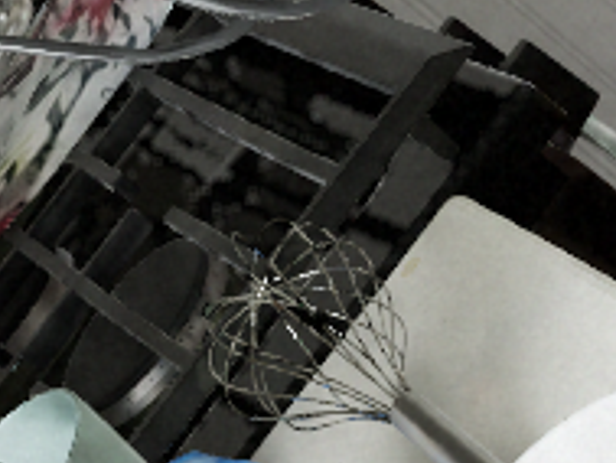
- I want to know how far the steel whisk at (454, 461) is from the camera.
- approximately 4.0 ft
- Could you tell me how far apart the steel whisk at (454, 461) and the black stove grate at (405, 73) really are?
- approximately 0.9 ft
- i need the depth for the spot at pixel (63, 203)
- approximately 5.6 ft
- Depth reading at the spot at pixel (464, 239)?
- approximately 4.6 ft
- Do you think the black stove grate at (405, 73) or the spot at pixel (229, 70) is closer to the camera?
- the black stove grate at (405, 73)
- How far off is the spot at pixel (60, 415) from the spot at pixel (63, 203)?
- approximately 1.9 ft
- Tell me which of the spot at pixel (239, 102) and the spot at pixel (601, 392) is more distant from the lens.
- the spot at pixel (239, 102)
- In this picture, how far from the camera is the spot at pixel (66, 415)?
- approximately 3.7 ft
